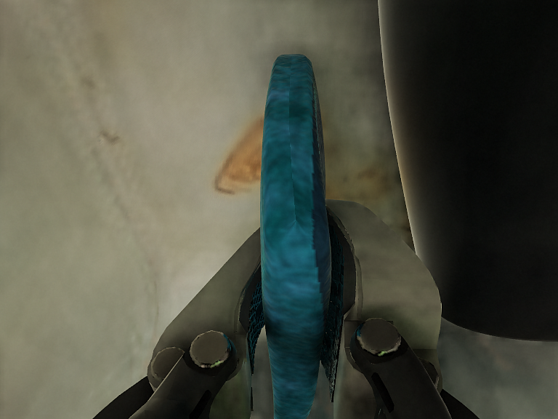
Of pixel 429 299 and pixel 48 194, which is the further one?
pixel 48 194

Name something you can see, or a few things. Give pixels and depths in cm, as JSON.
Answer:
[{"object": "blue sponge", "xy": [301, 153], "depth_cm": 8.8}]

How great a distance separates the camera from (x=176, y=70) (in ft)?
0.50

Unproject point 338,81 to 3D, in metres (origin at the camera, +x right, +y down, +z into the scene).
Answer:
(0.023, -0.048, 0.160)

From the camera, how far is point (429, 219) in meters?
0.14

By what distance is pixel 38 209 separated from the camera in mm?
133

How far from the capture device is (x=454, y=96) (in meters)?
0.10

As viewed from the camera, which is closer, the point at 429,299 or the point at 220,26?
the point at 429,299

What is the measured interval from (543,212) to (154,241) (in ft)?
0.51

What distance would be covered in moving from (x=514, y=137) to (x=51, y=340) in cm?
14.3

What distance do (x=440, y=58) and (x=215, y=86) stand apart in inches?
3.40

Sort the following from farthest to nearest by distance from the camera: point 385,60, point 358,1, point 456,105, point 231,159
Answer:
point 231,159 → point 358,1 → point 385,60 → point 456,105

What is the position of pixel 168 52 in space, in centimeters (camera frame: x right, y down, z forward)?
(-3.9, -5.5, 14.9)

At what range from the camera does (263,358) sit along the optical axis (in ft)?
0.63

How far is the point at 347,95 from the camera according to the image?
16.4 cm

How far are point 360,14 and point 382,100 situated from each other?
1.31 inches

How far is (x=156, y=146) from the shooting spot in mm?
171

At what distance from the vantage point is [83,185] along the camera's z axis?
0.518 feet
